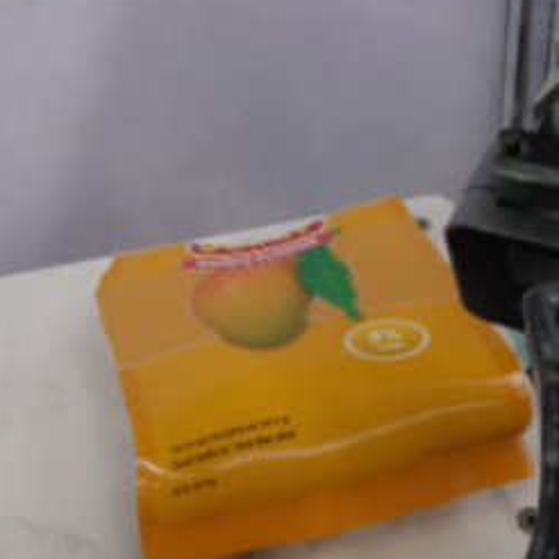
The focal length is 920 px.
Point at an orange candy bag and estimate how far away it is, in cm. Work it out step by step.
Location: (353, 353)
Endpoints: (127, 414), (499, 335)
Size in pixels = sqrt((499 - 127)^2 + (414 - 335)^2) = 380 px
True size: about 13.1 cm
Distance from the camera = focal length * true size / size in pixels = 920 * 13.1 / 380 = 31.7 cm
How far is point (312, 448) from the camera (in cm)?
30.7
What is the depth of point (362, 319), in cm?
33.2
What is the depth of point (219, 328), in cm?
34.1
